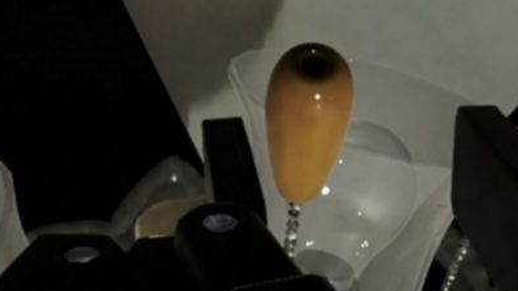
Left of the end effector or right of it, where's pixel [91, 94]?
left
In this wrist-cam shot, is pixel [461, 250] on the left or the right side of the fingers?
right
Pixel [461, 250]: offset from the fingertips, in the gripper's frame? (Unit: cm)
5.3 to the right, 6.8 down, 8.2 forward
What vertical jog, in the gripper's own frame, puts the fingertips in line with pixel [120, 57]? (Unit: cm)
11.4 down
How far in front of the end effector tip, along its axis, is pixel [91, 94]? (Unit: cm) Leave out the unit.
39.1
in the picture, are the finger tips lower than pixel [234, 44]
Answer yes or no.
yes
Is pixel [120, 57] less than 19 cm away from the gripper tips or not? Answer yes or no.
no
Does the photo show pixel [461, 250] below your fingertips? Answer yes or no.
yes
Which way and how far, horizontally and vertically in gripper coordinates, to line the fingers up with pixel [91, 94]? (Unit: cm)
7.7 to the left, 13.2 down
